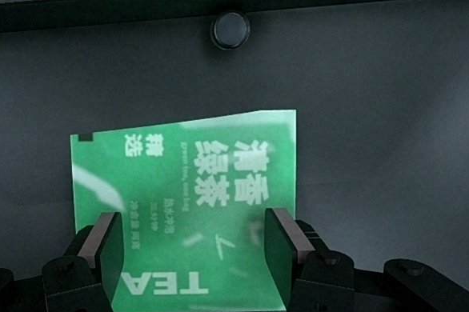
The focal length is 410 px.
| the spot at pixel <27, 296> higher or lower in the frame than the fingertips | Lower |
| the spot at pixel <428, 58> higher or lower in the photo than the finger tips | Higher |
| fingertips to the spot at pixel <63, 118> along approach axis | 0.016 metres |
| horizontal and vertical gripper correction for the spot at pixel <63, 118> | 0.051 metres to the left, 0.042 metres up |
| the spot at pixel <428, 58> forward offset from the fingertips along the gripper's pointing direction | 0.015 metres |
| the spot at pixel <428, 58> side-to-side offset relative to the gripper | 0.087 metres to the right |
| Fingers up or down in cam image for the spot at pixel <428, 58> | Up |
